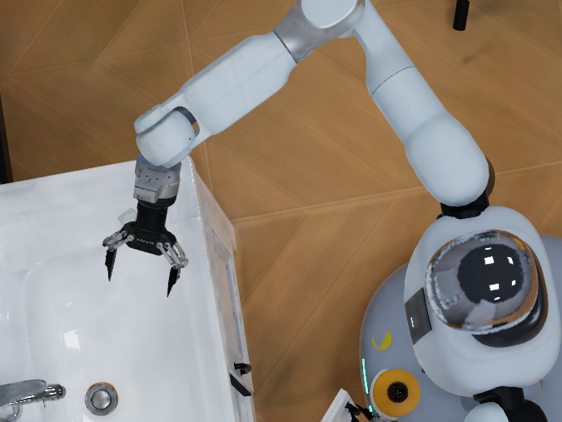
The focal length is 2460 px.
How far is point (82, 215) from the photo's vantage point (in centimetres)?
452.3

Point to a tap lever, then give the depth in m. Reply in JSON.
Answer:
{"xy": [22, 388], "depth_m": 4.288}

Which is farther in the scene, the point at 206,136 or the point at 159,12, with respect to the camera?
the point at 159,12

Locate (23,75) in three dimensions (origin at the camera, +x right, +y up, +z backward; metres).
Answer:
(-0.560, 0.295, -5.360)

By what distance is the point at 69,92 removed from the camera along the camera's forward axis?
534.4 cm

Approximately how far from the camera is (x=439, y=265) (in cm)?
367.8

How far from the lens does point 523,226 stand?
12.867 feet

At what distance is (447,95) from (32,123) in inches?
35.45

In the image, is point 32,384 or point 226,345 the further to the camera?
point 226,345

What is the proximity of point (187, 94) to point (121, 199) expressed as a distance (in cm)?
52.6

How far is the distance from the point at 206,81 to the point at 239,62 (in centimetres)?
6.4

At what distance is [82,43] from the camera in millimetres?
5358

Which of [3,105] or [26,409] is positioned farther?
[3,105]

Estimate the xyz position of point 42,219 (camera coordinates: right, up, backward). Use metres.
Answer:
(-0.438, -0.015, -4.530)

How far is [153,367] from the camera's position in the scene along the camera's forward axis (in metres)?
4.57

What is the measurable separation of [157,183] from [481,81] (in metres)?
1.40

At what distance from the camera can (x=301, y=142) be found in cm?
527.9

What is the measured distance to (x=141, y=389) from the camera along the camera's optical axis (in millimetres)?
4581
